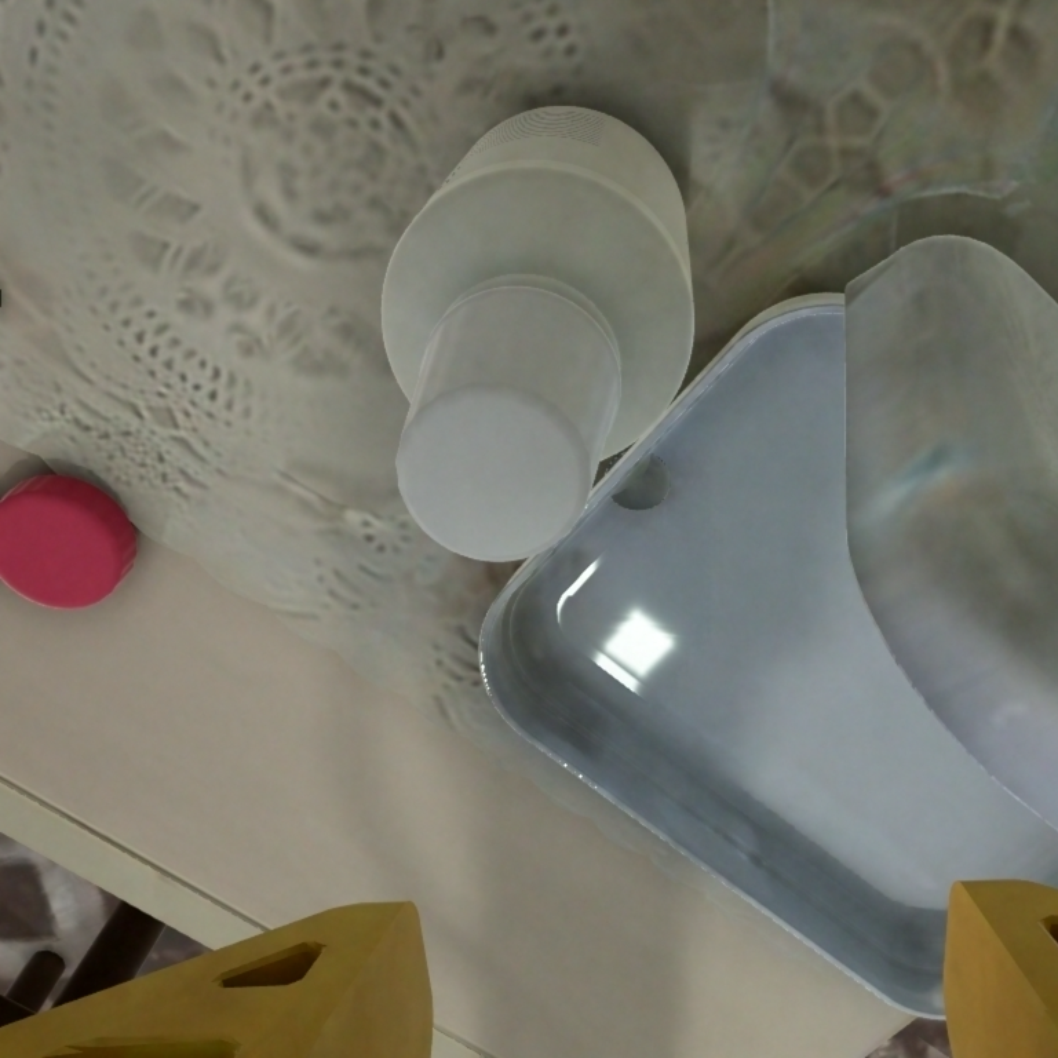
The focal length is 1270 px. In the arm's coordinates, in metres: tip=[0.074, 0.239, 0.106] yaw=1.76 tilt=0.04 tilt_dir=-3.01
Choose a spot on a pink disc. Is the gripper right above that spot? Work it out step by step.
Pink disc: pixel (76, 533)
Going straight down, the gripper lands at: (668, 314)
Gap right in the picture ≈ -0.121 m
Gap up in the picture ≈ -0.039 m
Picture right, in the arm's axes = (cos(yaw), sin(yaw)) = (cos(1.76), sin(1.76)) = (-0.188, 0.982)
Picture up, in the arm's axes = (-sin(yaw), cos(yaw)) = (-0.982, -0.188)
Move = gap right × picture right + gap up × picture up = -0.121 × (-0.188, 0.982) + (-0.039) × (-0.982, -0.188) = (0.061, -0.111) m
New position = tip + move = (0.074, 0.239) + (0.061, -0.111) = (0.135, 0.128) m
Distance to move = √(0.061² + (-0.111)²) = 0.127 m
Lined up (within 0.02 m)? 0.127 ≥ 0.02, so no
